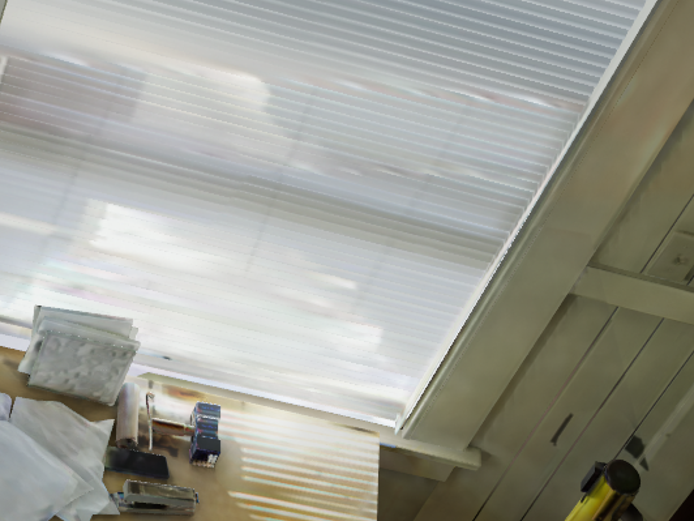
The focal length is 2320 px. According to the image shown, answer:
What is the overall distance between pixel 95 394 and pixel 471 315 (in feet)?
2.175

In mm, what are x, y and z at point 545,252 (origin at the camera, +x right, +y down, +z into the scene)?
(328, -13, 3827)

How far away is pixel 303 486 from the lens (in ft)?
13.281

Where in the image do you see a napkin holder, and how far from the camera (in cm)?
[103, 354], 391.6 cm

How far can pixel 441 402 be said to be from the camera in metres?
4.146

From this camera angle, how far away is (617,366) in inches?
160.59

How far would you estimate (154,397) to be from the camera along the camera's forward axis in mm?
4065

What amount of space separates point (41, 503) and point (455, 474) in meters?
0.882

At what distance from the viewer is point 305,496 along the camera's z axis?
4.036 meters

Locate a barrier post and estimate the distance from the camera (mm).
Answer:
(592, 511), 3965 mm

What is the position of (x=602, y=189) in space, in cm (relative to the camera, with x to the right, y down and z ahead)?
(40.7, -11.2, 370.6)

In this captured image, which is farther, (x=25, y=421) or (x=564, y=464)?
(x=564, y=464)

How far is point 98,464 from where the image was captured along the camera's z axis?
12.862ft

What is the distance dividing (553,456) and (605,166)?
809 millimetres

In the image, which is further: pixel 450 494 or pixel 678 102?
pixel 450 494

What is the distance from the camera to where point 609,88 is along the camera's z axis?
11.685 ft

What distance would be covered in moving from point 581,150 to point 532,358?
21.97 inches

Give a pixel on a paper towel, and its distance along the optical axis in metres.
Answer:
(31, 486), 3.831 metres

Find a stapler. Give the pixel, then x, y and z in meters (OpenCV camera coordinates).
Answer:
(131, 495), at (-0.360, 0.391, 3.858)

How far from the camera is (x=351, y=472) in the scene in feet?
13.457

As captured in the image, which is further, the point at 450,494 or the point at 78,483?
the point at 450,494
